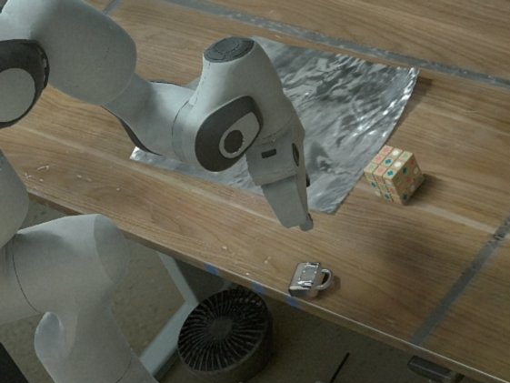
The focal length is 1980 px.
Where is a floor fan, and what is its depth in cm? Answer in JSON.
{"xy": [235, 352], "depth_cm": 397.0}
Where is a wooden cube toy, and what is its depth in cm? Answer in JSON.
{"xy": [403, 173], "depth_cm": 289.2}
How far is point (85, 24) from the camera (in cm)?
236.8
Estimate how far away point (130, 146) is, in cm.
323.2
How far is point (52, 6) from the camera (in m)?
2.34
